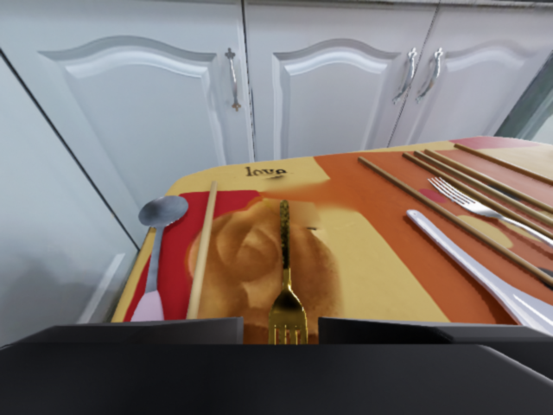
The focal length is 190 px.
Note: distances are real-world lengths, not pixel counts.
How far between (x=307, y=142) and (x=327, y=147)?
2.83 inches

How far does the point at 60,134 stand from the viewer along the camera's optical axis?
0.438 m

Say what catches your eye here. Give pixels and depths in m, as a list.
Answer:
- wooden chopstick (476, 175): 0.229 m
- gold fork (280, 316): 0.106 m
- white soup spoon (541, 315): 0.103 m
- silver spoon (166, 214): 0.178 m

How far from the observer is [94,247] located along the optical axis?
0.505m

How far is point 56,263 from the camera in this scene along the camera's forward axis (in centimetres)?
40.8

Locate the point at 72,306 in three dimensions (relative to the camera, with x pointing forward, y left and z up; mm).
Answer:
(433, 472, -228)

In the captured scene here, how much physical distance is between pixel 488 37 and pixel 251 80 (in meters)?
0.614

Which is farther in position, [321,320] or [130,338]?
[321,320]

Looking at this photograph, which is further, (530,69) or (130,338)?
(530,69)

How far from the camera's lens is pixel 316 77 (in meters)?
0.463

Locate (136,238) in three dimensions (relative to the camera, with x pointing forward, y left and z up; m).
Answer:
(0.656, 0.491, -0.107)

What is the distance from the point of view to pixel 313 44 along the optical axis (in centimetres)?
42.3

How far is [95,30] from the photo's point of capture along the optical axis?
35.2cm

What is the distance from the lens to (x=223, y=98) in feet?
1.490

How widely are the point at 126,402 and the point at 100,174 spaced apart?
26.75 inches

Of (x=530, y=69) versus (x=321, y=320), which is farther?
(x=530, y=69)

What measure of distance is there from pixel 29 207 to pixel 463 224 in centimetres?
67.8

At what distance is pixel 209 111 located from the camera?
0.466m
